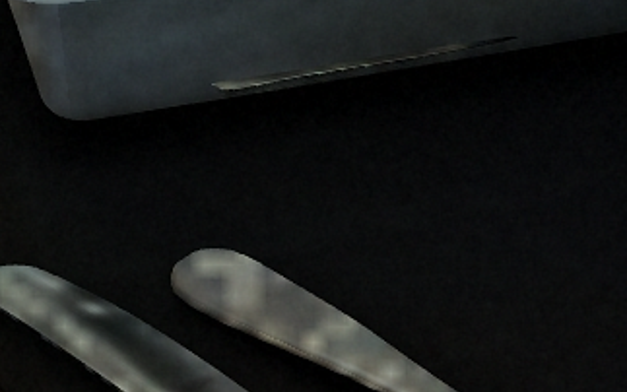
The spot at (152,156) is how far from the camera?
A: 478 millimetres B: 846 millimetres
=> B
The spot at (264,301) is how far from the camera?
A: 803 millimetres B: 7781 millimetres C: 1713 millimetres D: 3651 millimetres
=> A
The spot at (624,195) is how far from the camera?
A: 514 millimetres B: 834 millimetres
=> B
The spot at (286,35) is how far from the camera?
A: 1739 millimetres B: 843 millimetres
=> B
The spot at (558,233) is how far from the camera?
A: 402 millimetres B: 825 millimetres C: 576 millimetres
=> B
The spot at (416,86) is how far from the camera?
A: 218 millimetres B: 862 millimetres C: 434 millimetres
=> B
How far off is the spot at (583,146) from whoever took this picture?
A: 2196 millimetres B: 1363 millimetres C: 846 millimetres D: 525 millimetres
=> C
